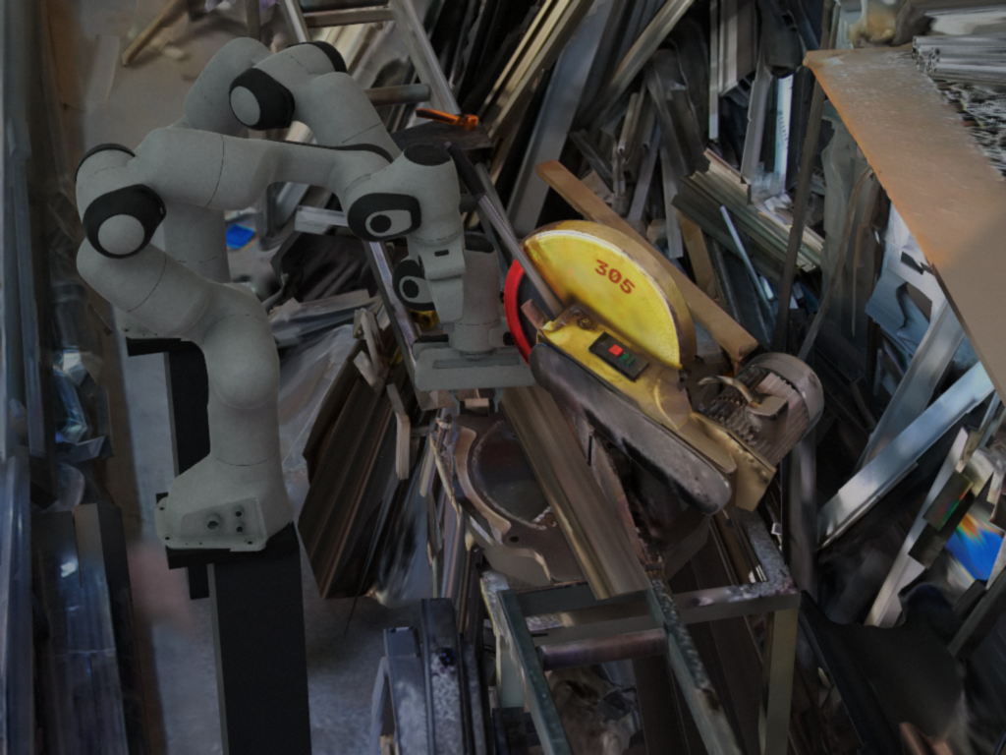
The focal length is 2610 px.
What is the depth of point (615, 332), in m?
4.013
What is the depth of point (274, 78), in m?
4.212
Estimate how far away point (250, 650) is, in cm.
429.1
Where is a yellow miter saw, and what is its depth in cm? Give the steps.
Location: (562, 307)
Edge pixels: (550, 394), (651, 253)
Apparent size = √((651 − 550)² + (394 − 253)²) = 173 px
Real size ≈ 26.3 cm
Depth = focal length × real size ÷ apparent size = 2610 × 26.3 ÷ 173 = 396.8 cm
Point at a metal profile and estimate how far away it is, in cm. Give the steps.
Location: (546, 426)
Edge pixels: (548, 503), (596, 479)
Apparent size = √((596 − 548)² + (503 − 479)²) = 54 px
Real size ≈ 8.5 cm
Depth = focal length × real size ÷ apparent size = 2610 × 8.5 ÷ 54 = 410.8 cm
